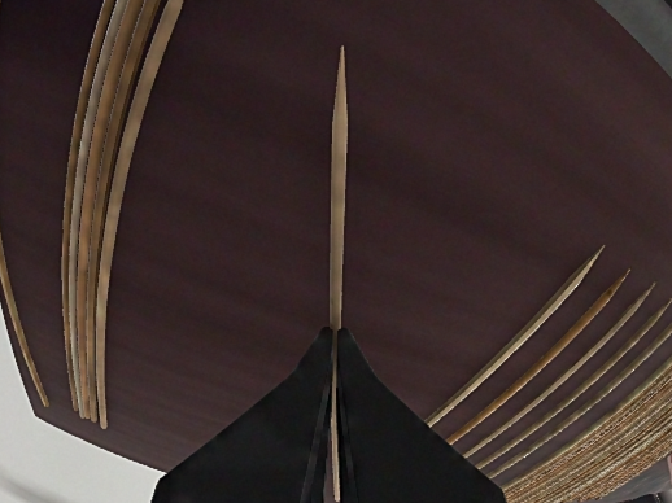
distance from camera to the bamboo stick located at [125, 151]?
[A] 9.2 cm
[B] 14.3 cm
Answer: [A] 9.2 cm
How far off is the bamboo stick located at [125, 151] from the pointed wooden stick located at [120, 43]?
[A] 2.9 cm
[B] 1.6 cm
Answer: [A] 2.9 cm
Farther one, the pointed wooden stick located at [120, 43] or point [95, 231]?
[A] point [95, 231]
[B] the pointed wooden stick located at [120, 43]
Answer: [A] point [95, 231]
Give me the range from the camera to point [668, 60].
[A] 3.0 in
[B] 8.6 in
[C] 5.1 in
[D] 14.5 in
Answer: [B] 8.6 in
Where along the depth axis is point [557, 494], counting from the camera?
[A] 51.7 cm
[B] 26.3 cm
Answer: [B] 26.3 cm
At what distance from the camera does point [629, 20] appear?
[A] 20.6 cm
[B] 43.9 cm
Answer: [A] 20.6 cm
